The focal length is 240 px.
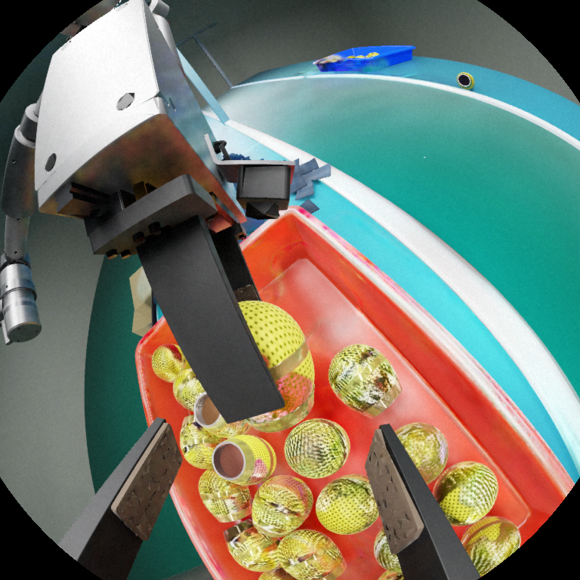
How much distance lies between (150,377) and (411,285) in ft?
1.150

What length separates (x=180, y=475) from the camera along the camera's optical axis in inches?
7.35

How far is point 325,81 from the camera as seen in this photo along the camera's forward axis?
74.3 centimetres

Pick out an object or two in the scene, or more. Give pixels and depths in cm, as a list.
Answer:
- blue tray (335, 64): 75.7 cm
- patterned barrel-shaped container (306, 559): 10.5 cm
- speckled yellow-green ornament (318, 438): 15.4 cm
- yellow patterned container (279, 495): 14.9 cm

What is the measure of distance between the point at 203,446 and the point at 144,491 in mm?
189

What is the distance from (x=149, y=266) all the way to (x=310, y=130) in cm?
61.2

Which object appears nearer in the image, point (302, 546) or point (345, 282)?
point (302, 546)

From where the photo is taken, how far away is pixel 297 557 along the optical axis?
107 mm

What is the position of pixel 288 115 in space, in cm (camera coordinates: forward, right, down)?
(65.0, -0.4, -58.7)

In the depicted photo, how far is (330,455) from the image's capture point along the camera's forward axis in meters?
0.146

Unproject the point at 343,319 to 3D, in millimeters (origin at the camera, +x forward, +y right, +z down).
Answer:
(256, 58, 33)

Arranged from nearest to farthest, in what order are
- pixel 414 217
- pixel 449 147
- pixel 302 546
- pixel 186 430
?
pixel 302 546 < pixel 186 430 < pixel 414 217 < pixel 449 147

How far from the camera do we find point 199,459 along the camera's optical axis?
19.4cm

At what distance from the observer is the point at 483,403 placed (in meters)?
0.112

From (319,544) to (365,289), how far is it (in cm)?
24.1

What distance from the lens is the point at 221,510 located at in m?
0.155

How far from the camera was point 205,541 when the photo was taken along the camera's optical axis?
0.430ft

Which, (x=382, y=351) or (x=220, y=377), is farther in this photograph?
(x=382, y=351)
